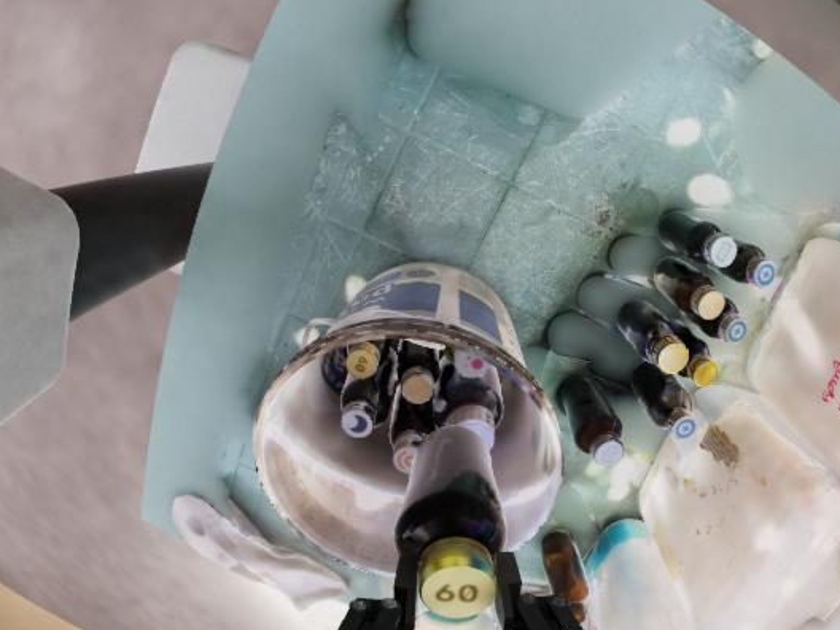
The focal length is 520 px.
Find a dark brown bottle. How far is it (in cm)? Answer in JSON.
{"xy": [591, 409], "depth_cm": 50.1}
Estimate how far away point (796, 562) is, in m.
0.346
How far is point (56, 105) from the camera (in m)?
1.087
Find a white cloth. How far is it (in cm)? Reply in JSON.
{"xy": [258, 559], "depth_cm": 60.8}
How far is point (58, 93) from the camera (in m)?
1.077
